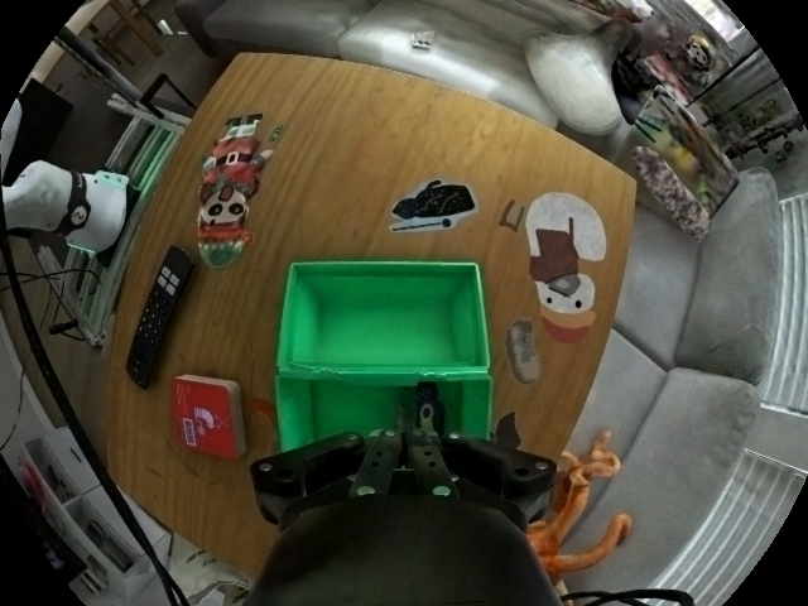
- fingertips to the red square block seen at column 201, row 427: left: 18.4 cm / down: 3.5 cm / forward: 3.0 cm
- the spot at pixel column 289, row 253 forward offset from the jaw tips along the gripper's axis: 5.6 cm
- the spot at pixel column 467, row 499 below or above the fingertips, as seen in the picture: below
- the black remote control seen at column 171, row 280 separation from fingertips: 24.5 cm
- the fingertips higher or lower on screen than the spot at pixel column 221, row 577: higher
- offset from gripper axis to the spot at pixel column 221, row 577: left: 24.6 cm / down: 29.2 cm
